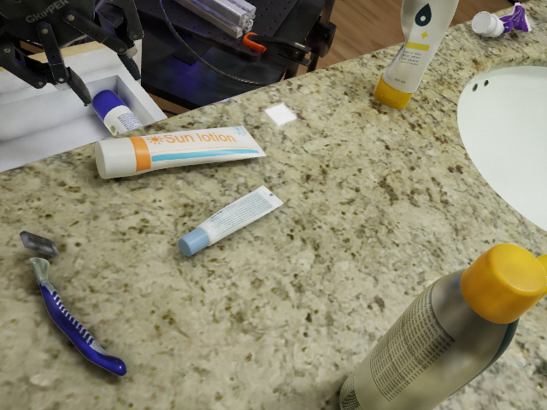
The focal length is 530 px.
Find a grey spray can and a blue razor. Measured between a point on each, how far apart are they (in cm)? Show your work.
Grey spray can: at (396, 367), depth ≈ 30.4 cm
Blue razor: at (92, 354), depth ≈ 35.5 cm
Difference in the image plane ≈ 19.3 cm
Depth difference = 35.5 - 30.4 = 5.1 cm
Total distance = √(difference in the image plane² + depth difference²) = √(19.3² + 5.1²) = 20.0 cm
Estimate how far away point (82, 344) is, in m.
0.359
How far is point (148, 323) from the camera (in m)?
0.393
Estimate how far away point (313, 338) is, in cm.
41.5
